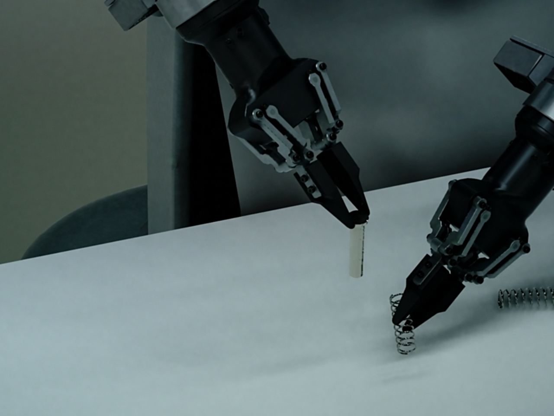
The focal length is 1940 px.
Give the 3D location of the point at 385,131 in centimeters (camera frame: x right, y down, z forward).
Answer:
(9.8, -6.8, 174.9)

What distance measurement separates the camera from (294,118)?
4.793ft

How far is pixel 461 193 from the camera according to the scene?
59.79 inches

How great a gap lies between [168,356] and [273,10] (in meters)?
0.324

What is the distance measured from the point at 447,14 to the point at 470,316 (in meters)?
0.294

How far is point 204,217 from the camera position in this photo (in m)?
2.094

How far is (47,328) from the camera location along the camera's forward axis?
1600 millimetres

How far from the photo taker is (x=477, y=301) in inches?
63.99

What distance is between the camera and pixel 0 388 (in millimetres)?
1547

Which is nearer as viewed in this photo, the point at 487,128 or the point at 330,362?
the point at 330,362

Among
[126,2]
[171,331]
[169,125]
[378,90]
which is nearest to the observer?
[126,2]

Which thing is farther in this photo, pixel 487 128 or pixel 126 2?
pixel 487 128

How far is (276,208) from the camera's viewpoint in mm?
1728

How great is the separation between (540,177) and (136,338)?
0.354m

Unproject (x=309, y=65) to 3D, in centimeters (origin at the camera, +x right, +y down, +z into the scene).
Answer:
(2.5, -10.9, 148.3)

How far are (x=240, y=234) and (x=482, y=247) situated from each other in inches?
9.62

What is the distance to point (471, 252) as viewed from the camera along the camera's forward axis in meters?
1.568
